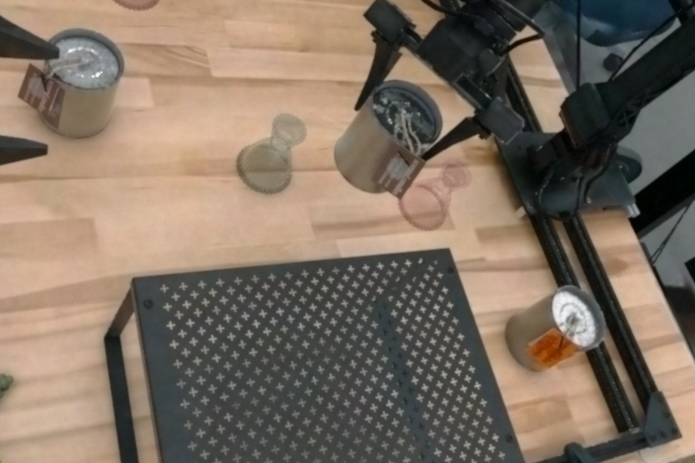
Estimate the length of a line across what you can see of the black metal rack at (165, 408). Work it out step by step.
Physical size ~ 35.1 cm
Opposite edges: (116, 433), (478, 327)
Apparent size = sqrt((478 - 116)**2 + (433 - 327)**2) = 377 px
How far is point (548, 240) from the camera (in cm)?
99.5
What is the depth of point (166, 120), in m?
0.858
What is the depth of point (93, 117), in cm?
77.5
